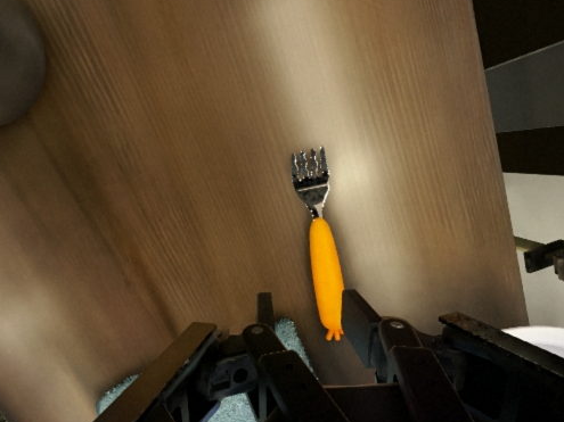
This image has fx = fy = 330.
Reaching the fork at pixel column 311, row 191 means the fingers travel 1.7 centimetres to the right, 5.1 centimetres up and 8.4 centimetres forward.
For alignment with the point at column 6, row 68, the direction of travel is left.
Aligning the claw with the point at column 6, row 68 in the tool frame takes 16.1 centimetres to the left and 12.2 centimetres up.
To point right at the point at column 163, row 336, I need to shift 9.8 centimetres to the left and 6.5 centimetres down.
